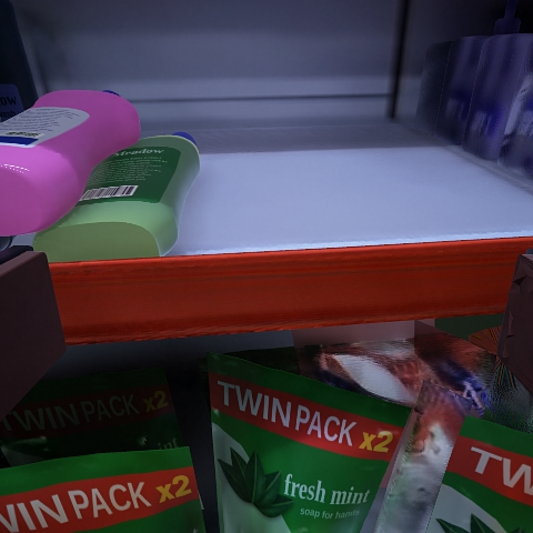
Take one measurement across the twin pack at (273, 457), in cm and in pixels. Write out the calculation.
Real span ~ 14.6 cm
Opposite edges: (213, 440), (378, 487)
Span in the image = sqrt((378 - 213)**2 + (487 - 440)**2) = 172 px
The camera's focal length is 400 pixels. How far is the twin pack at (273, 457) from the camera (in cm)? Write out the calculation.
Depth = focal length * real span / span in the image = 400 * 14.6 / 172 = 34.0 cm
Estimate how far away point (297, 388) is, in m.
0.318
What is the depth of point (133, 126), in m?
0.324
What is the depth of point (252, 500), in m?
0.346
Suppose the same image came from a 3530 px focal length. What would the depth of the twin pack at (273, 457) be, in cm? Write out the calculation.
Depth = focal length * real span / span in the image = 3530 * 14.6 / 172 = 299.6 cm
